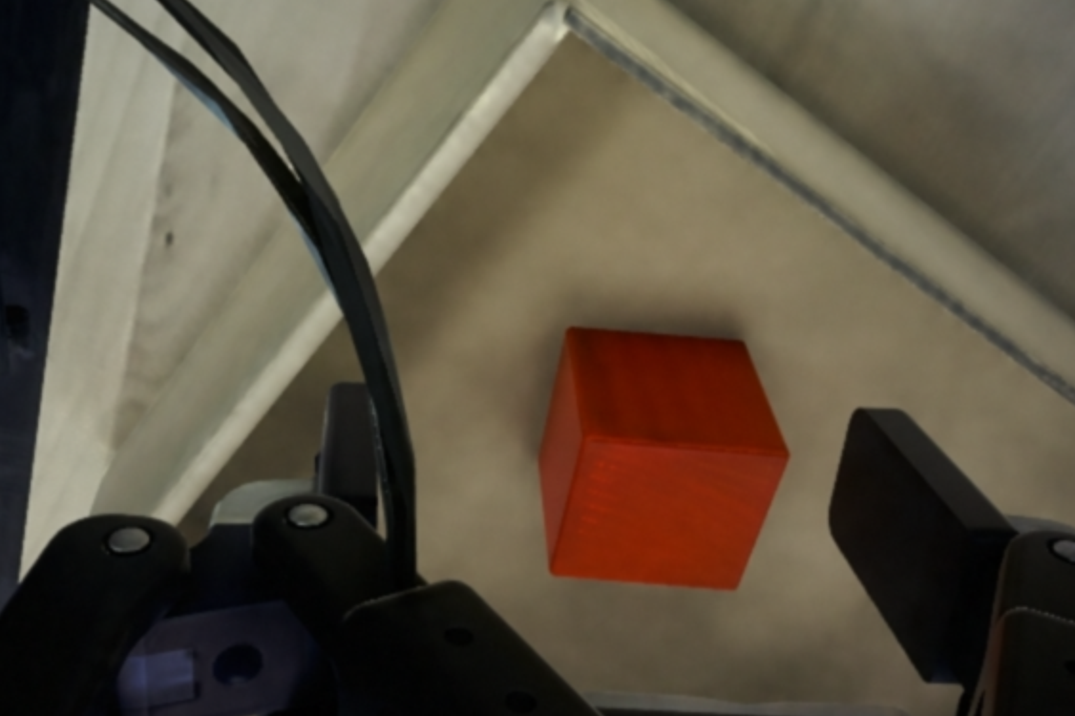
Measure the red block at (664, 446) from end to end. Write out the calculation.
Real size: about 6.9 cm
Endpoints: (653, 584), (674, 334)
Size in pixels = sqrt((674 - 653)^2 + (584 - 334)^2) = 251 px
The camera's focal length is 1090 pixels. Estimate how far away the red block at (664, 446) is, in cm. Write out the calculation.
Depth = focal length * real size / size in pixels = 1090 * 6.9 / 251 = 30.0 cm
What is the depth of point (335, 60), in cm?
27.1
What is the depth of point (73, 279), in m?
0.314
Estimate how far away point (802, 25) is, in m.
0.261
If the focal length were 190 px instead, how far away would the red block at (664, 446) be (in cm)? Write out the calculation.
Depth = focal length * real size / size in pixels = 190 * 6.9 / 251 = 5.2 cm
